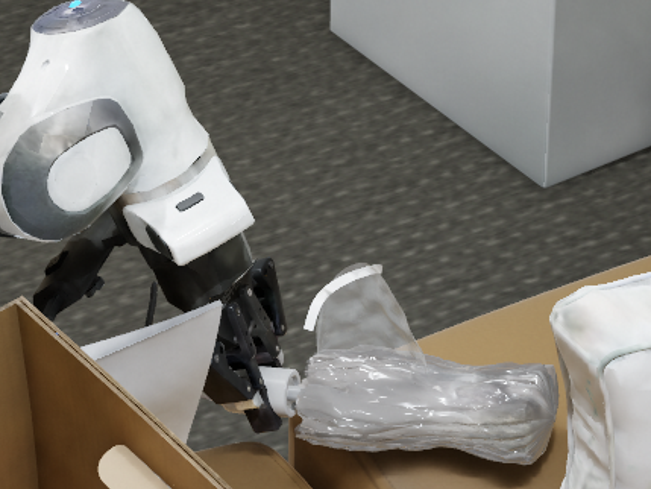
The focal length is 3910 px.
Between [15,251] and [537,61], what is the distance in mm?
558

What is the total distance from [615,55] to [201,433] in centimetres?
63.4

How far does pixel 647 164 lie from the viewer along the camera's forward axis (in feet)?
13.306

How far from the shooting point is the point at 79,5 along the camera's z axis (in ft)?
9.020

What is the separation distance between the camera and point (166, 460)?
244.7 centimetres

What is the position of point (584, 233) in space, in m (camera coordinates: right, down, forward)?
(0.262, -0.011, 3.952)

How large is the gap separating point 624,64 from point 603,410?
1.587 metres

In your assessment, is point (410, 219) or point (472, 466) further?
point (410, 219)

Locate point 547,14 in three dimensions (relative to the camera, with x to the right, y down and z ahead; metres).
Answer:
(0.221, -0.229, 3.904)

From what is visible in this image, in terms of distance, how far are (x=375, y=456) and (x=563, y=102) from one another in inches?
45.33

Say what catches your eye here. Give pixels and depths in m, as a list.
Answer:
- clear folded umbrella (389, 388): 2.820 m

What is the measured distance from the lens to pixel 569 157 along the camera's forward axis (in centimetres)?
401.5

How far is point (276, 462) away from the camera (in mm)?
2916

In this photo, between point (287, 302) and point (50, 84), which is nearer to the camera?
point (50, 84)

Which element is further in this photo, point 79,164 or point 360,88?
point 360,88

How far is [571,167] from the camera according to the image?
4025 mm

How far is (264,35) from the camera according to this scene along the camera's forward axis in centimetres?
425.5

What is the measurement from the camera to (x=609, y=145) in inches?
159.18
